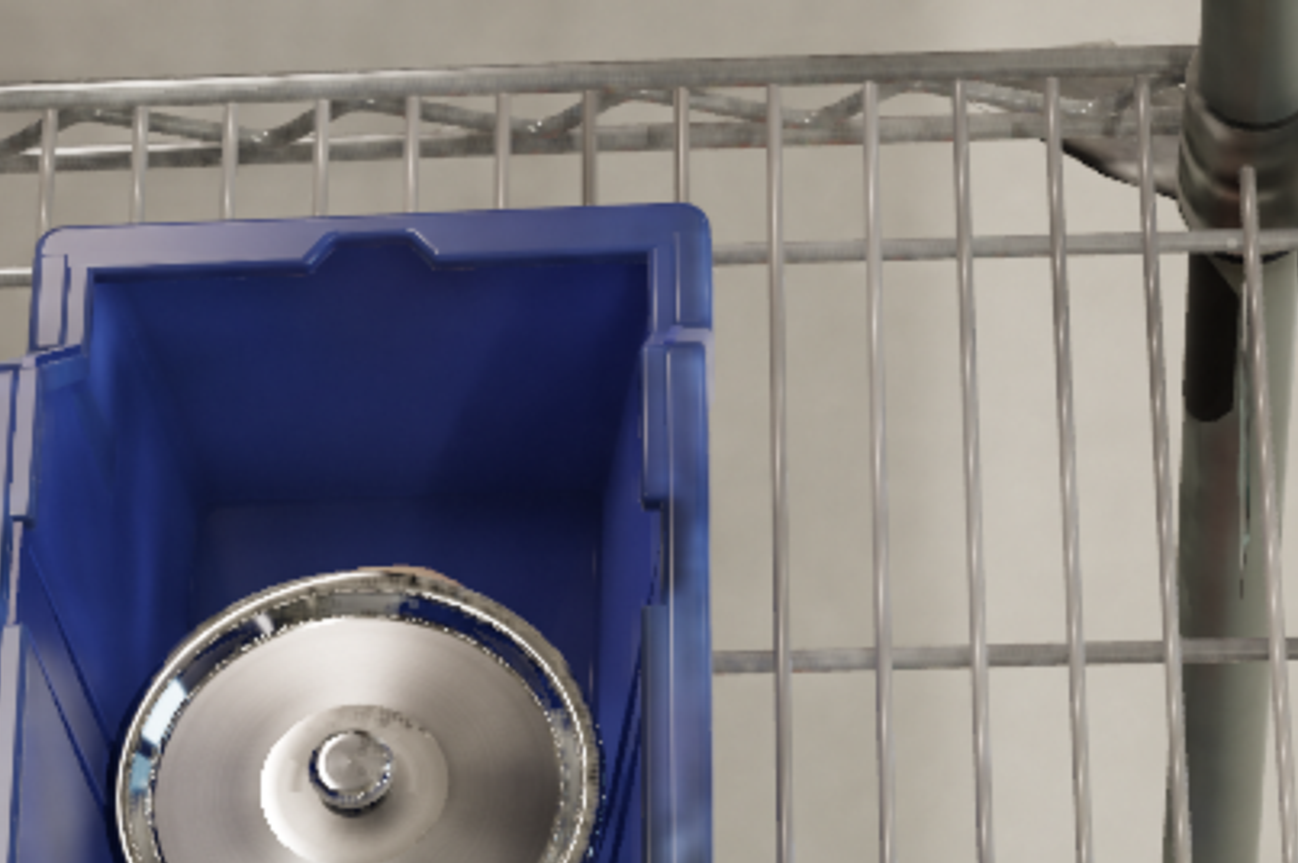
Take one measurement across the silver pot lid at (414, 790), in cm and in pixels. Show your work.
True span ≈ 9.9 cm
Endpoints: (103, 790), (605, 790)
Apparent span = 605 − 103 = 502 px
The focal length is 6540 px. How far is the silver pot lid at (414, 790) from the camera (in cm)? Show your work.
Depth = focal length × true span / apparent span = 6540 × 9.9 / 502 = 129.0 cm
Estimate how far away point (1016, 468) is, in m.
2.230
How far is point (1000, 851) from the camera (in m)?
2.151
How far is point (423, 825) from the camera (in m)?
1.275
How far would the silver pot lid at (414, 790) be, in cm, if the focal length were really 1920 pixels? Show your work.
Depth = focal length × true span / apparent span = 1920 × 9.9 / 502 = 37.9 cm
